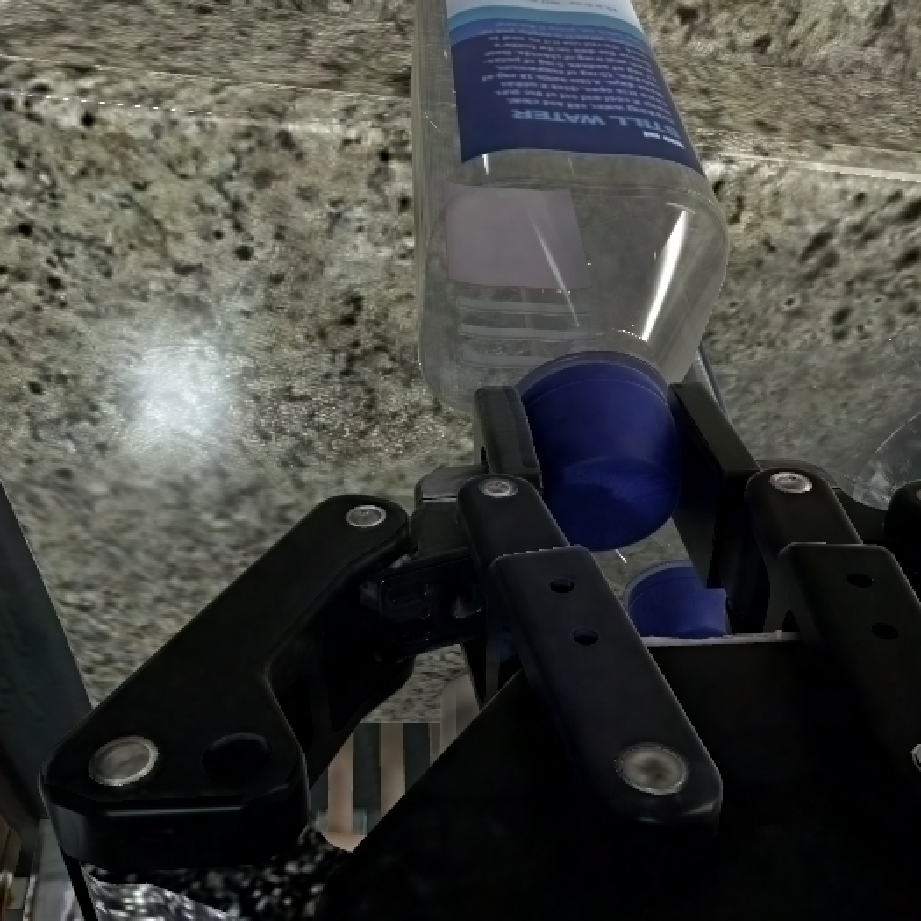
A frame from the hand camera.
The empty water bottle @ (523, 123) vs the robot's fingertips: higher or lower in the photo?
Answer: Higher.
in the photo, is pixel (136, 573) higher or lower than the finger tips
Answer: Lower.
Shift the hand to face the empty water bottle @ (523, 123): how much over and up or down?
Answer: Left: 0.9cm, up: 5.1cm.
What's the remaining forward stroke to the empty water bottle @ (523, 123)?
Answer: 3.6cm.
